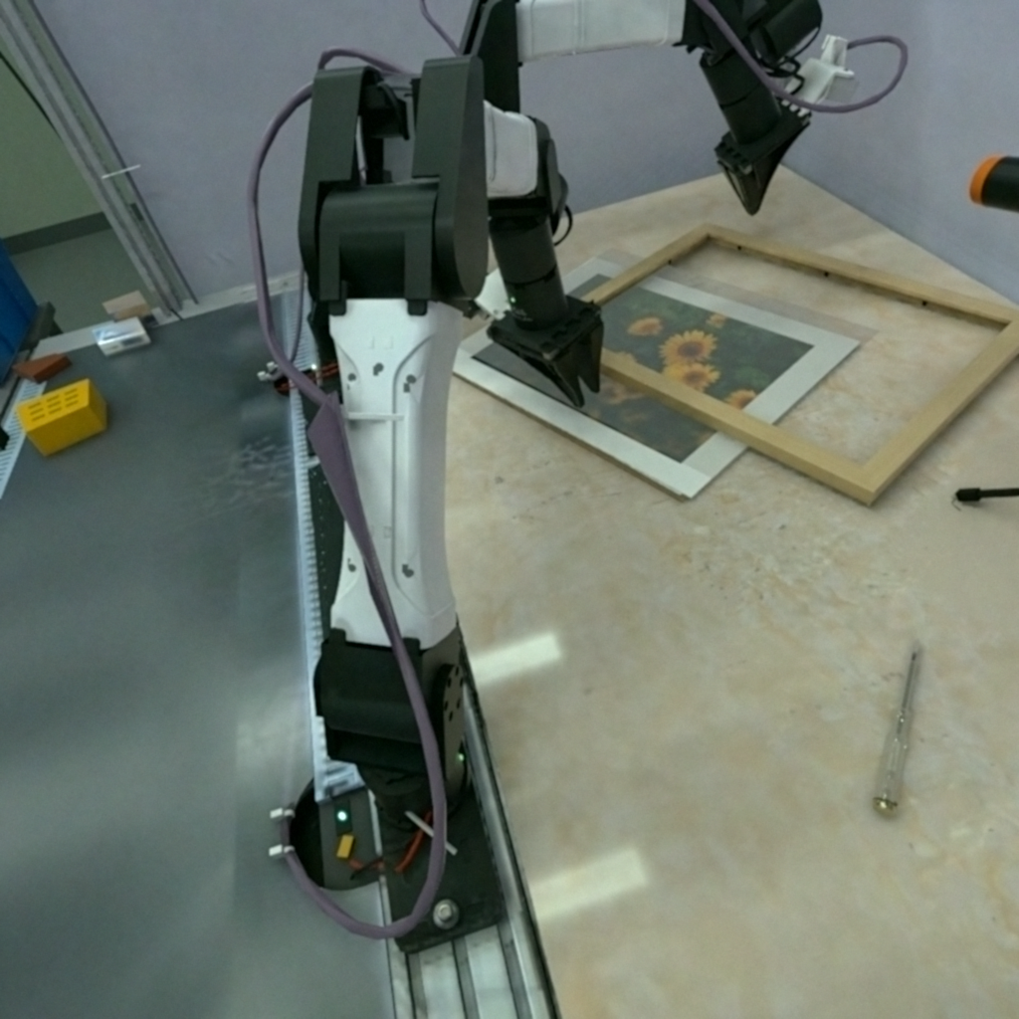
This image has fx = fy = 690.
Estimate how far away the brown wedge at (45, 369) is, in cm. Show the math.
Actual size ≈ 7.7 cm
Edge pixels: (20, 377), (70, 362)
Apparent size = √((70 - 20)² + (377 - 362)²) = 52 px
Distance from the camera = focal length × actual size / apparent size = 690 × 7.7 / 52 = 102.2 cm
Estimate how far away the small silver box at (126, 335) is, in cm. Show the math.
Actual size ≈ 6.9 cm
Edge pixels: (98, 344), (145, 330)
Apparent size = √((145 - 98)² + (344 - 330)²) = 49 px
Distance from the camera = focal length × actual size / apparent size = 690 × 6.9 / 49 = 97.2 cm
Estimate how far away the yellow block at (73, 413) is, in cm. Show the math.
Actual size ≈ 10.7 cm
Edge pixels: (25, 432), (104, 401)
Apparent size = √((104 - 25)² + (432 - 401)²) = 85 px
Distance from the camera = focal length × actual size / apparent size = 690 × 10.7 / 85 = 86.9 cm
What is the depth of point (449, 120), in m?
0.35
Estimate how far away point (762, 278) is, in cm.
90.6
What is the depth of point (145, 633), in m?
0.65
